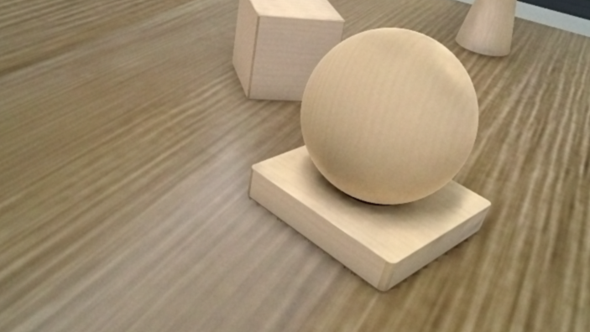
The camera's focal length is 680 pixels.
farther from lens, the surface at (x=152, y=90) or the square wooden plate near (x=299, y=192) = surface at (x=152, y=90)
the surface at (x=480, y=215) distance from the wooden ball near (x=371, y=127) (inches) = 1.8
camera-to-surface at (x=515, y=75) distance (inches) = 11.1
